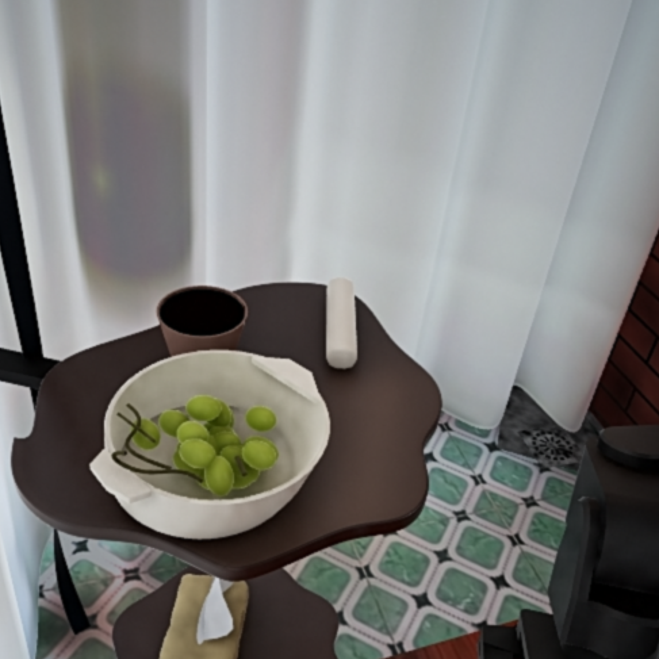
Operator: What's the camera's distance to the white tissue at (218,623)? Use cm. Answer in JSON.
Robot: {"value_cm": 94.5}
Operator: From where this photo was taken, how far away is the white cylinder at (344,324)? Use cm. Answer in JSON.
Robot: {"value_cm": 78.0}
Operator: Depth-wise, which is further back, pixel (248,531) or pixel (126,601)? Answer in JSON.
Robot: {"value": "pixel (126,601)"}
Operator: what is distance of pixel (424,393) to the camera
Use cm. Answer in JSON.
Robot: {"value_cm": 74.7}
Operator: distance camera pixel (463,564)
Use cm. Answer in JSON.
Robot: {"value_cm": 136.5}
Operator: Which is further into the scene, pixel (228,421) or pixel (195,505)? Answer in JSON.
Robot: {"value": "pixel (228,421)"}
